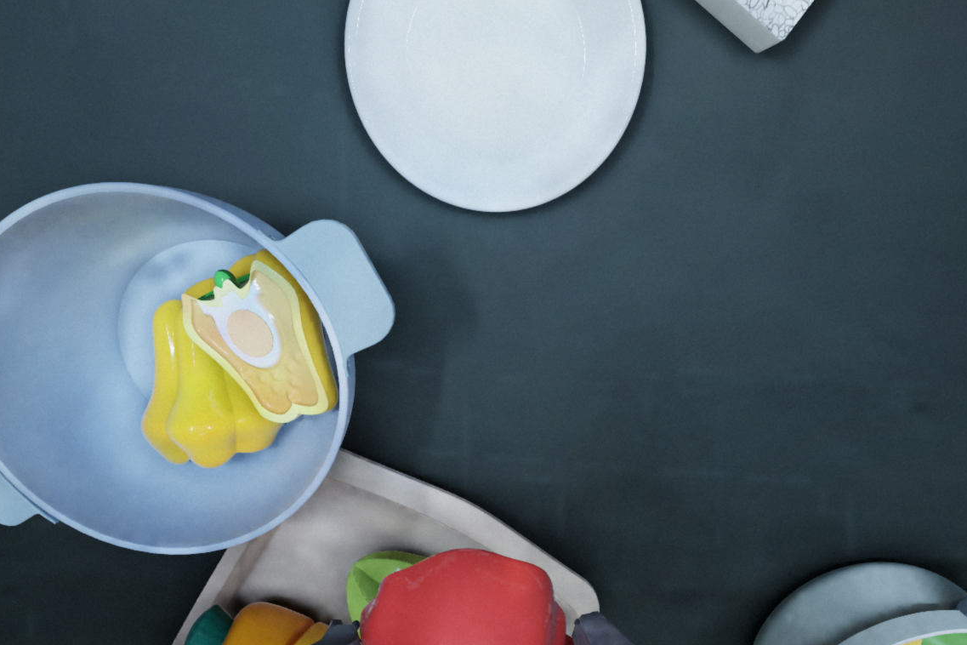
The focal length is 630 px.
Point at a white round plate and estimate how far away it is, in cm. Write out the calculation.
Location: (479, 87)
Opposite edges: (344, 44), (646, 44)
Size in the image = 646 - 344 = 302 px
Actual size: about 9.9 cm
Depth = focal length * actual size / size in the image = 630 * 9.9 / 302 = 20.7 cm
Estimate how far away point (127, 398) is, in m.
0.244
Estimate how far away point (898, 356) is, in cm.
25.4
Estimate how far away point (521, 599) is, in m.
0.129
